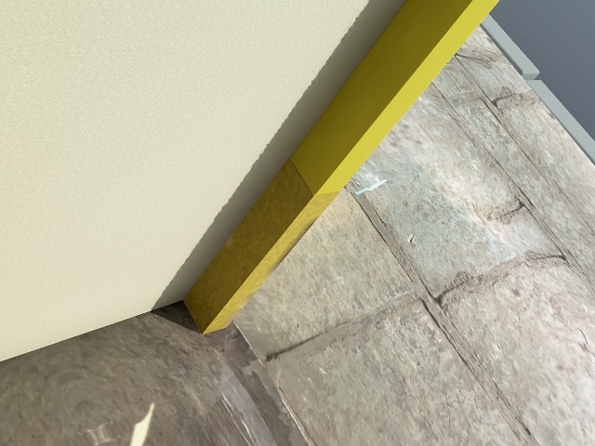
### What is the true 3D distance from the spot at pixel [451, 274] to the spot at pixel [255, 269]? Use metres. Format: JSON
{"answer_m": 1.03}

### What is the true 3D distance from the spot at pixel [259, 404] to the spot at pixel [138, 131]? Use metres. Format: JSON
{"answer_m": 0.73}

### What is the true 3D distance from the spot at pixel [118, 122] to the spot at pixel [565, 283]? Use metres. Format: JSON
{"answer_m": 2.03}

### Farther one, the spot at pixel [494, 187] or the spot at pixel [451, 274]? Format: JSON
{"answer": "spot at pixel [494, 187]"}

